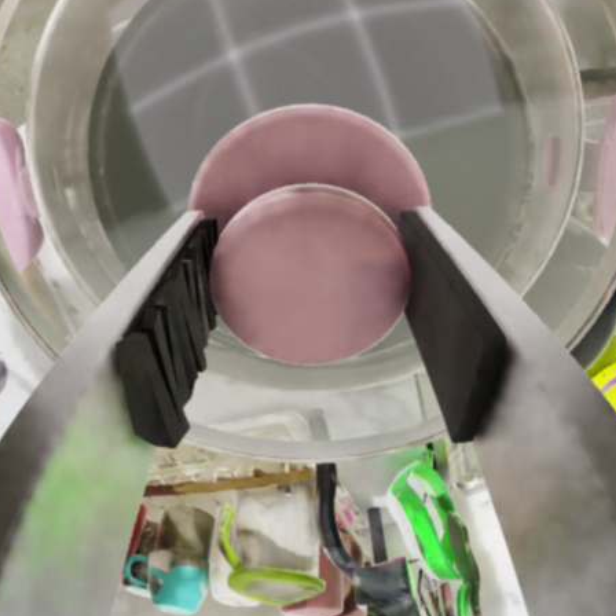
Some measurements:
**Question:** Could you estimate how far the bright green utensil at pixel (418, 539) is from the camera? Answer in a sentence.
**Answer:** Its depth is about 301 mm.

**Question:** dist the bright green utensil at pixel (418, 539) to the spot at (57, 417)? Tell me briefly.
**Answer:** approx 354 mm

**Question:** Is distance camera to the spot at (376, 512) smaller than 900 mm? (Y/N)
**Answer:** Y

**Question:** distance from the spot at (326, 558) to the spot at (373, 596)? Tell me briefly.
**Answer:** Somewhere around 94 mm.

**Question:** Depth to the spot at (406, 215), please. Answer in a sentence.
**Answer:** It's 79 mm away.

**Question:** Can you estimate how far the spot at (424, 194) is from the spot at (376, 512)? Tell me briefly.
**Answer:** Somewhere around 488 mm.

**Question:** Of the spot at (424, 194) and the spot at (373, 596), which one is farther from the camera? Answer in a sentence.
**Answer:** That's the spot at (373, 596).

**Question:** Estimate depth: the spot at (213, 490). Answer in a sentence.
**Answer:** It's 316 mm away.

